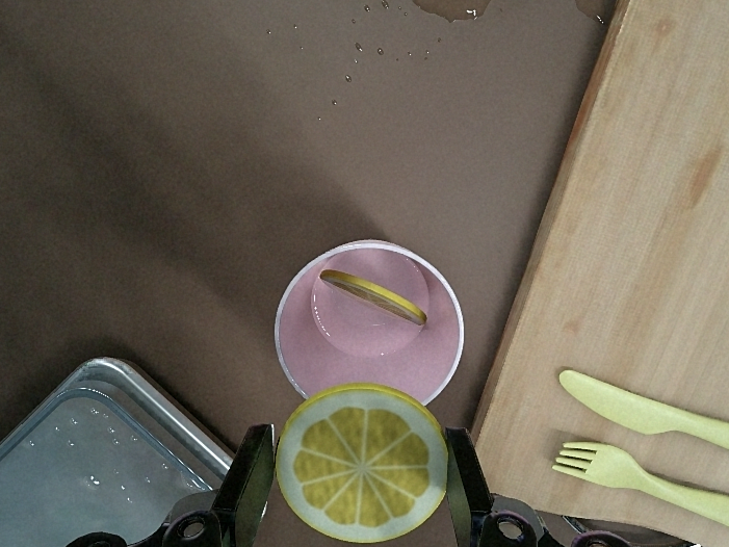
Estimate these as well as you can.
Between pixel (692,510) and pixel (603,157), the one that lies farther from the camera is pixel (692,510).
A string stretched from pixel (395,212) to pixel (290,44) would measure 4.2 inches.
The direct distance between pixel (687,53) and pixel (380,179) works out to 6.6 inches.
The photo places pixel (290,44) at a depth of 8.6 inches.
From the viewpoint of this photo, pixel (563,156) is 8.9 inches away.
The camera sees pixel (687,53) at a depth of 7.8 inches.
